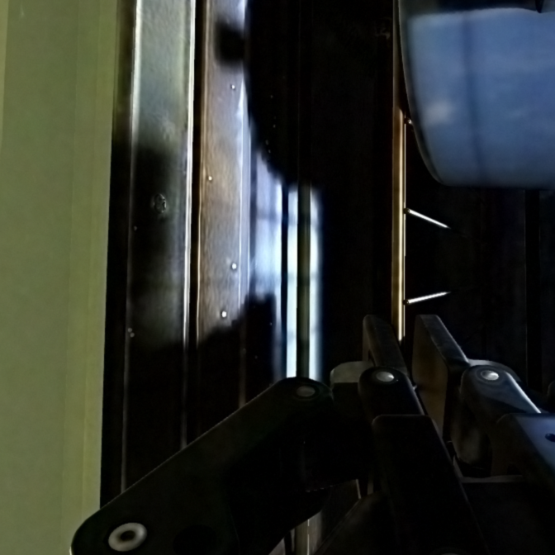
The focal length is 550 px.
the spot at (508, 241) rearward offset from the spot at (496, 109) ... 26.0 centimeters
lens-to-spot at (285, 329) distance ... 26.7 centimeters
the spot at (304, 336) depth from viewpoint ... 24.7 centimeters
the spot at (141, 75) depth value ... 16.6 centimeters
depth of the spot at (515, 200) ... 39.7 centimeters
